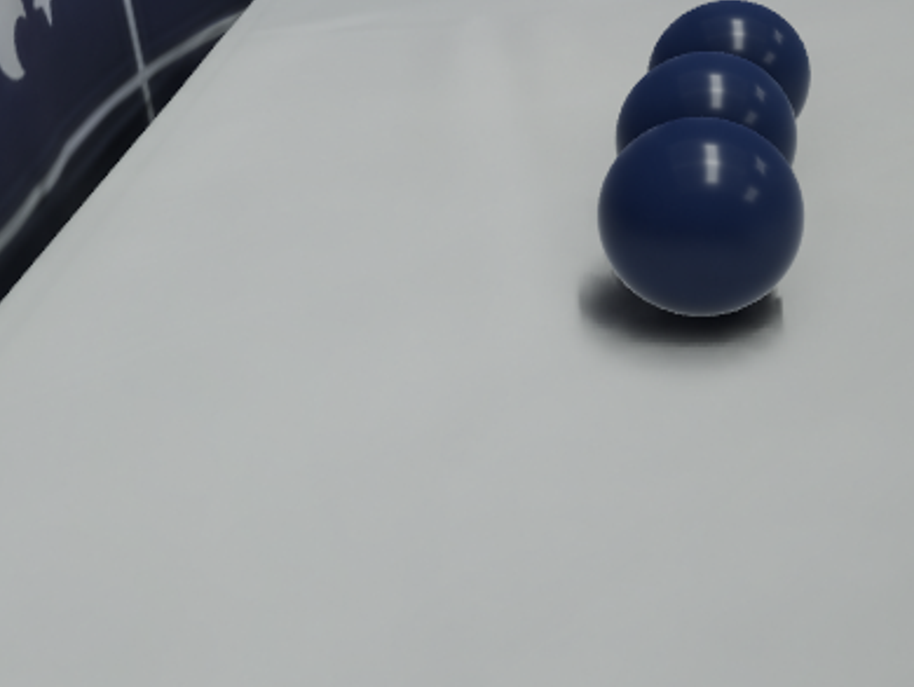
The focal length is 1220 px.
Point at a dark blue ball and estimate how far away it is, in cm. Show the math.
Position in the image: (669, 209)
Edges: (597, 216), (803, 216)
Apparent span = 803 − 597 = 206 px
True span ≈ 3.3 cm
Depth = focal length × true span ÷ apparent span = 1220 × 3.3 ÷ 206 = 19.5 cm
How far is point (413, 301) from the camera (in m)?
0.233
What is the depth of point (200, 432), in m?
0.201
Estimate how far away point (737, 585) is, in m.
0.157
